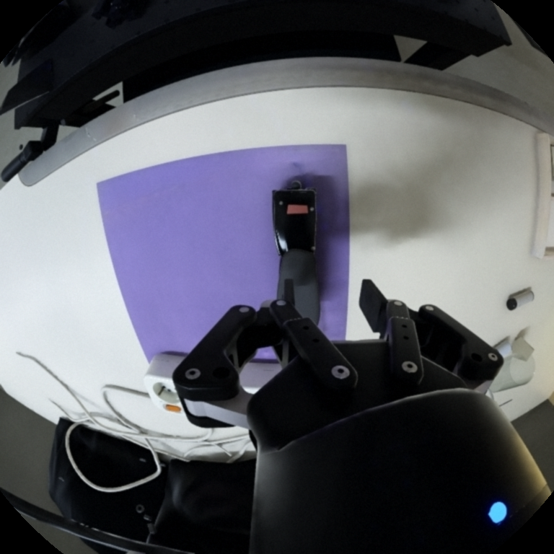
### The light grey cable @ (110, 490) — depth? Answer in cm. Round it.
approx. 27 centimeters

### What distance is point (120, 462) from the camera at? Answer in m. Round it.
approx. 0.36 meters

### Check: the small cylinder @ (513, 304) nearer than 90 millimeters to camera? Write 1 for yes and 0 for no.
0

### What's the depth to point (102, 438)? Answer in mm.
approx. 382 millimeters

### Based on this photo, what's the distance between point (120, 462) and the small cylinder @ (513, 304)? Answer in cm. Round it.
approx. 82 centimeters

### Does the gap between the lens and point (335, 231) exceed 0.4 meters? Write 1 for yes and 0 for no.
0

